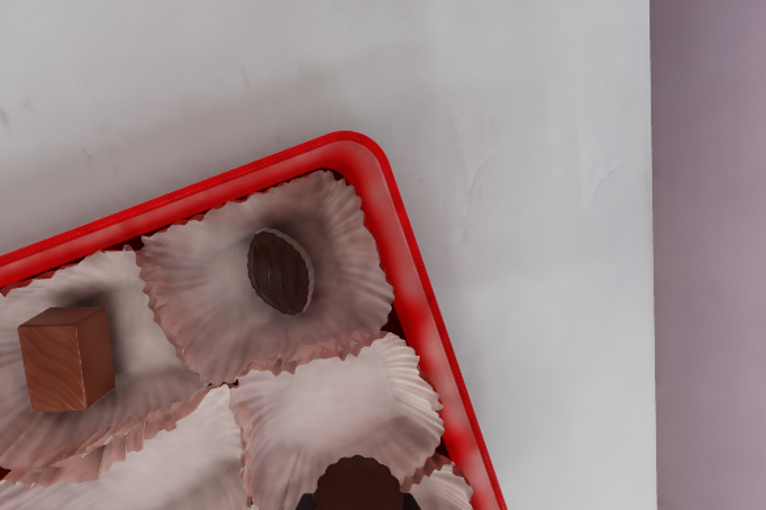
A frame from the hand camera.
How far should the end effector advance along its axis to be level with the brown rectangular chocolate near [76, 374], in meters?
0.025 meters.
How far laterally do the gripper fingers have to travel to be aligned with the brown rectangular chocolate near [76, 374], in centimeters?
Left: 9.6 centimeters.
